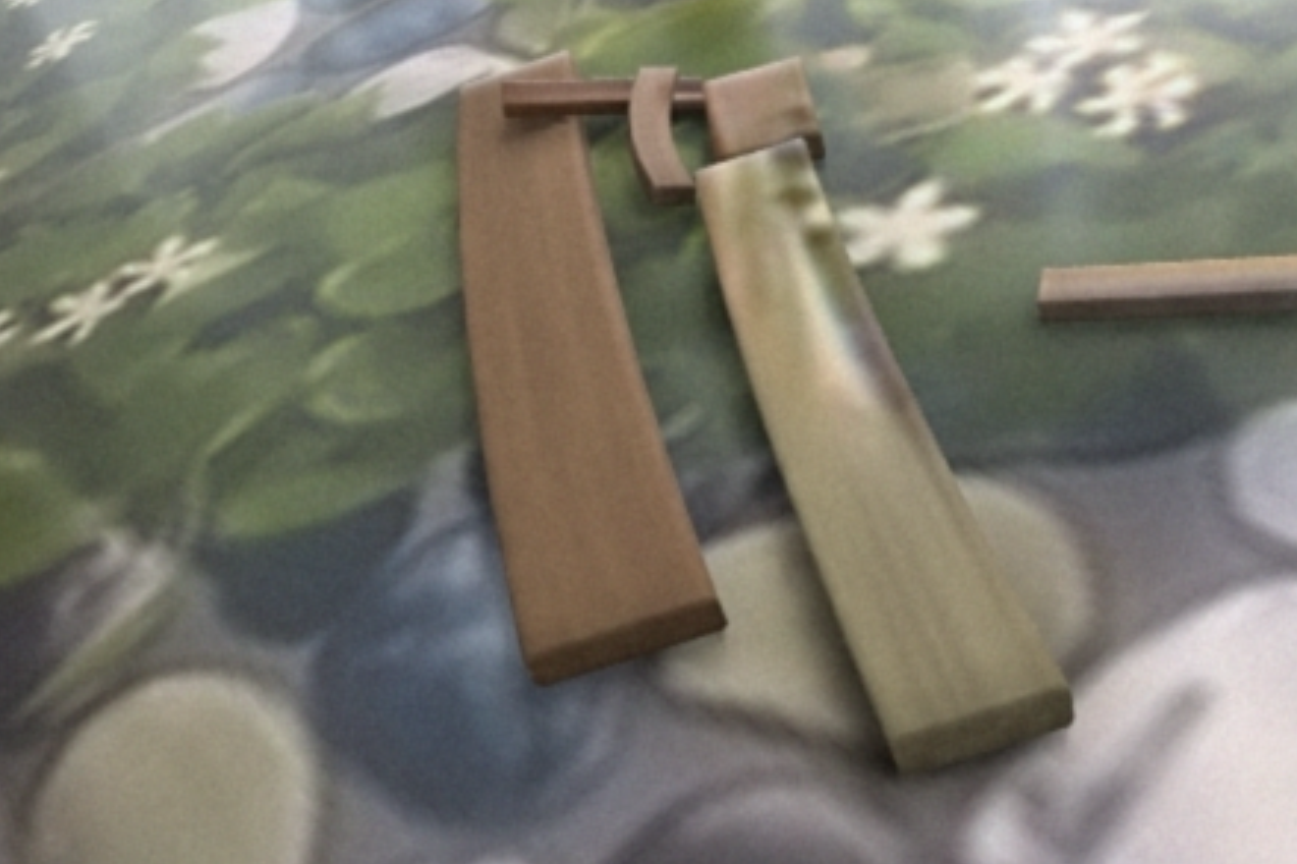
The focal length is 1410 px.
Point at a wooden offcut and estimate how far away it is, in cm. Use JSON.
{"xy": [962, 656], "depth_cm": 15.1}
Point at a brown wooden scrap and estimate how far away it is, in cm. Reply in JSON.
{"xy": [596, 490], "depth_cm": 18.7}
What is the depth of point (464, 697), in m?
0.176
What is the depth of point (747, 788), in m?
0.156
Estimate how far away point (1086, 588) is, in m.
0.164
